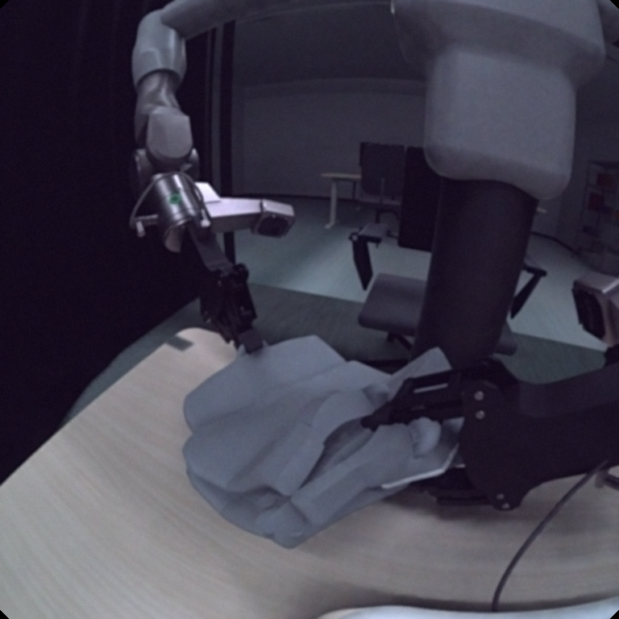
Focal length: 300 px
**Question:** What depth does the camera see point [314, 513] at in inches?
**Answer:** In camera coordinates, point [314, 513] has a depth of 4.0 inches.

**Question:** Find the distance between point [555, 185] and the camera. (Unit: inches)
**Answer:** Judging by eye, point [555, 185] is 8.6 inches from the camera.

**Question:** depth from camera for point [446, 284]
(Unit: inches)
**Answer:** Measured from the camera, point [446, 284] is 13.3 inches away.

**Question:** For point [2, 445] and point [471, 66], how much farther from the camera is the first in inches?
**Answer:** Seen from the camera, point [2, 445] lies further off than point [471, 66] by about 14.0 inches.

